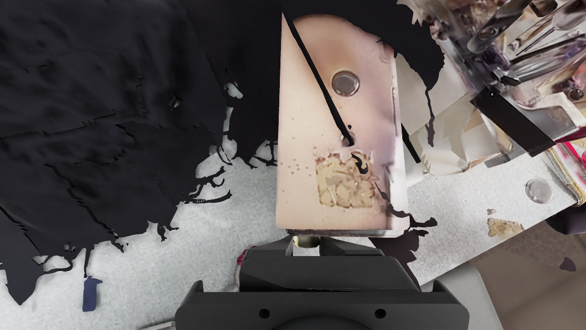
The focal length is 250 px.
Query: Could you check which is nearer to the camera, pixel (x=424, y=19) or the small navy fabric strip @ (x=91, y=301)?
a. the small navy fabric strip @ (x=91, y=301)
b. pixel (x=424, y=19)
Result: b.
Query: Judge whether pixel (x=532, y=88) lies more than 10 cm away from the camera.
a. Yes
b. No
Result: a.
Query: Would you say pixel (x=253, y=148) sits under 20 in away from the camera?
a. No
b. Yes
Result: b.
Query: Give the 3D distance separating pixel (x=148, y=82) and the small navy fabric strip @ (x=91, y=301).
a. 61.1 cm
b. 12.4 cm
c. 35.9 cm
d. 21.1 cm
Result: d.
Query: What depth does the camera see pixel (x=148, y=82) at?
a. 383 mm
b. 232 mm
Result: b.
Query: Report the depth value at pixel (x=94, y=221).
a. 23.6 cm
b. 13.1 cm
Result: a.
